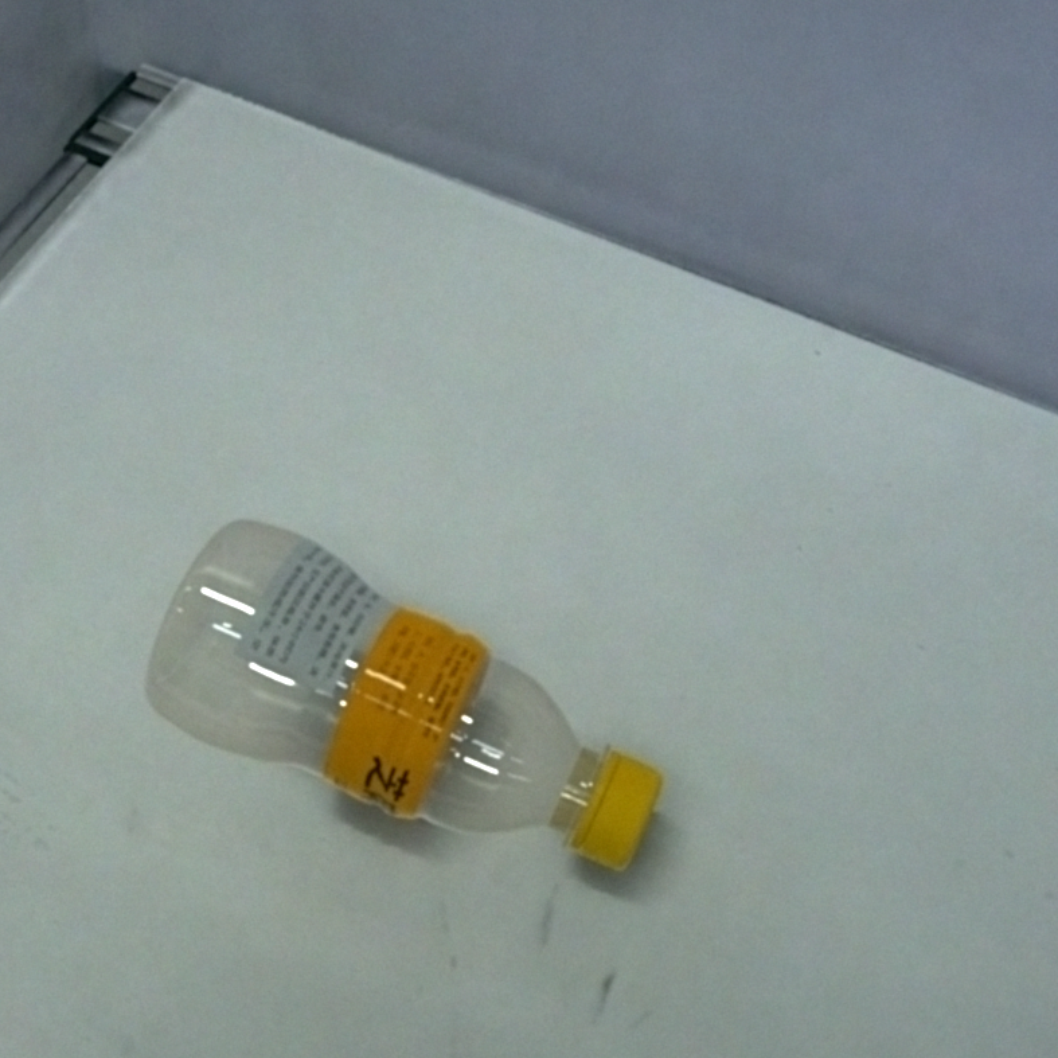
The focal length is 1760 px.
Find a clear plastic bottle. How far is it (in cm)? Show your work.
Position in the image: (264, 606)
Opposite edges: (170, 599), (597, 813)
Apparent size = √((597 − 170)² + (813 − 599)²) = 478 px
True size ≈ 13.3 cm
Distance from the camera = focal length × true size / apparent size = 1760 × 13.3 / 478 = 49.0 cm
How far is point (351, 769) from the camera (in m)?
0.492
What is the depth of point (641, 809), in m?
0.488
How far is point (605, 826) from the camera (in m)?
0.488
